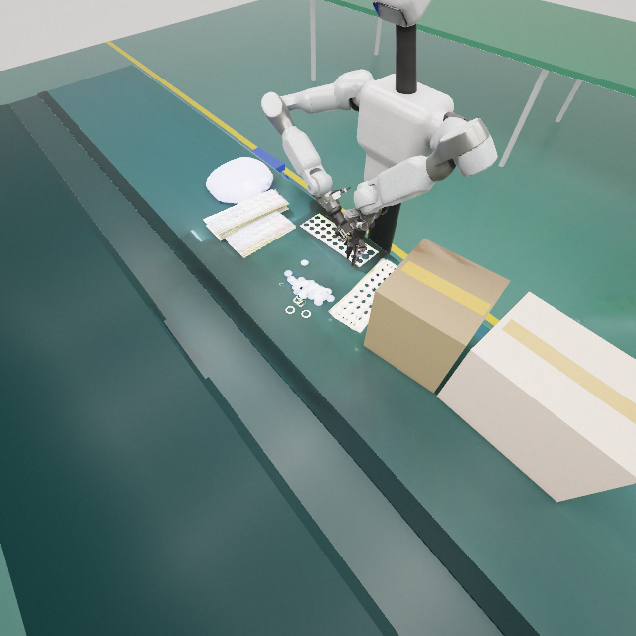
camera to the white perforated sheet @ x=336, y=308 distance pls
1295 mm
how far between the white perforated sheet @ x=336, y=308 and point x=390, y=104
714 mm
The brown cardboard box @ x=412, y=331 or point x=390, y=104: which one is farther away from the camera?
point x=390, y=104
